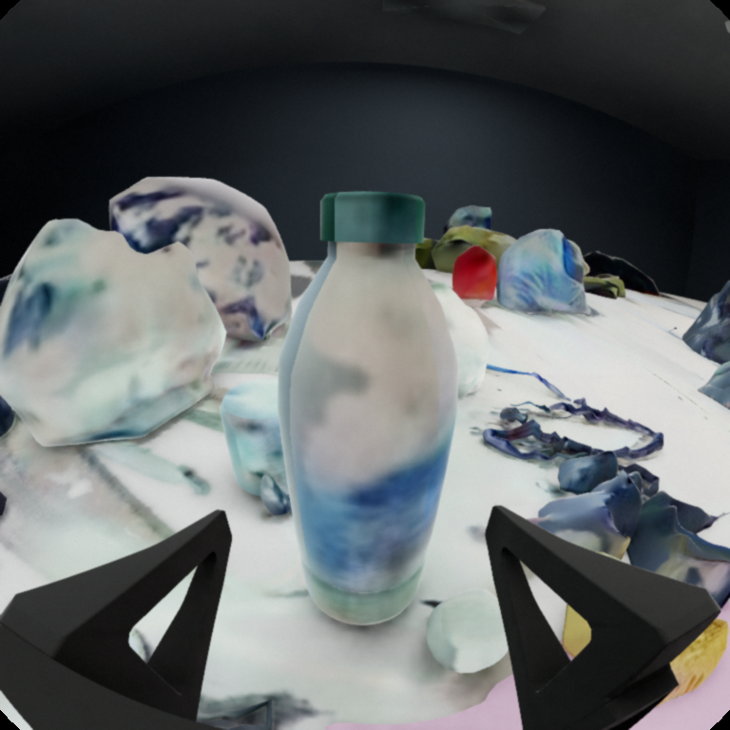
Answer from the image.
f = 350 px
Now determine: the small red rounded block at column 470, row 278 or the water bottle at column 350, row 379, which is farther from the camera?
The small red rounded block
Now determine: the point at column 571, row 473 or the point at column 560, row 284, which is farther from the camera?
The point at column 560, row 284
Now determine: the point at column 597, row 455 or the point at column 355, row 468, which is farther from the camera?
The point at column 597, row 455
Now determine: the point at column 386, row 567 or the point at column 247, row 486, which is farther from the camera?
The point at column 247, row 486
